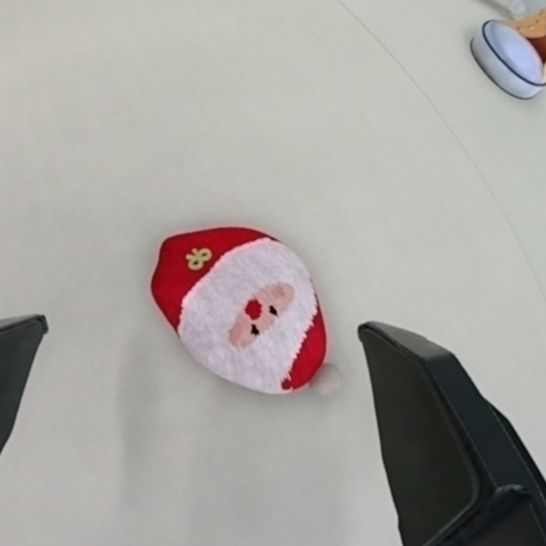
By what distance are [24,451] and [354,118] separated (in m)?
0.262

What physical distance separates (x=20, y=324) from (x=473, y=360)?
0.216 meters

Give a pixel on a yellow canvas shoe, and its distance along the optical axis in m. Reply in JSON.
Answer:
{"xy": [535, 44], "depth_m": 0.272}

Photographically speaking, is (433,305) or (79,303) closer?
(79,303)

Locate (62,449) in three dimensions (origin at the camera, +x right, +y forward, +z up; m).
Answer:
(-0.093, 0.127, -0.086)

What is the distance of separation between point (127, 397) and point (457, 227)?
207mm

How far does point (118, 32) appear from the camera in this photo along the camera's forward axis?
0.593 feet

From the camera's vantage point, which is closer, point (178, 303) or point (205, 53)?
point (178, 303)

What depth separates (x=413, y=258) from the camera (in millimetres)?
187

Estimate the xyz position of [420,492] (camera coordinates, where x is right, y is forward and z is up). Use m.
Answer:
(0.024, 0.045, -0.035)

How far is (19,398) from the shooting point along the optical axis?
64 millimetres

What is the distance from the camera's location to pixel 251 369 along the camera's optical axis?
0.393 ft

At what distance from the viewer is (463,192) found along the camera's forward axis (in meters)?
0.208

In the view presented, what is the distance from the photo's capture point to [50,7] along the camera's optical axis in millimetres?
175

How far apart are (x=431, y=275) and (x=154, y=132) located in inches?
6.89

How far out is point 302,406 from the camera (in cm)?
15.7

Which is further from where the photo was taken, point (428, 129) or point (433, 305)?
point (428, 129)

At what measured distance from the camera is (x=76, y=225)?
0.495ft
